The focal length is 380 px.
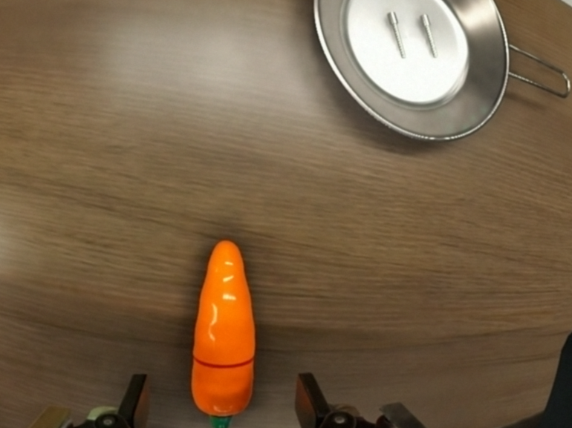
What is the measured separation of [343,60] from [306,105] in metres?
0.03

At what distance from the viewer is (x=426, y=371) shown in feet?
0.81

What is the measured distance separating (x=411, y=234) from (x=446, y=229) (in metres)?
0.03

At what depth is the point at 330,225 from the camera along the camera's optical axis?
0.22 metres

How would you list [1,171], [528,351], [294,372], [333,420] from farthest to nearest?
[528,351] → [294,372] → [1,171] → [333,420]

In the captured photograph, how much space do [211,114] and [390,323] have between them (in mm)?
168

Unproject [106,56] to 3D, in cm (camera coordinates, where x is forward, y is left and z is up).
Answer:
(18.7, 9.9, 8.9)

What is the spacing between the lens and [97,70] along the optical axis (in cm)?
18.7

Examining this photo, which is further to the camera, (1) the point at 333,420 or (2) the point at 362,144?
(2) the point at 362,144

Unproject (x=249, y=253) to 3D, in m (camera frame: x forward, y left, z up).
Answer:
(0.214, 0.020, -0.022)

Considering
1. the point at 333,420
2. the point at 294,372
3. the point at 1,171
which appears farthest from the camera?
the point at 294,372

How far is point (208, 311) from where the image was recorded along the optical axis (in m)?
0.19

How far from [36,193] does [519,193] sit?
0.32 meters

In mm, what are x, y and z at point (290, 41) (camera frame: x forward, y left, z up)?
(207, -5, 98)

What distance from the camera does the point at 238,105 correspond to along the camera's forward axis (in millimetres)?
205

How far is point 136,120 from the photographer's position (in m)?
0.19

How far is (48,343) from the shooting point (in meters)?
0.20

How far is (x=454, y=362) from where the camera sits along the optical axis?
25.1cm

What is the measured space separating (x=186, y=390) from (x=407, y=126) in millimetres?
202

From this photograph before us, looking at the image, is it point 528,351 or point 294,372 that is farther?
point 528,351

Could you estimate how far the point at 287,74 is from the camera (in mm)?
208

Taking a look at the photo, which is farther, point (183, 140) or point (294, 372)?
point (294, 372)

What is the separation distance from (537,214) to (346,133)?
170 millimetres
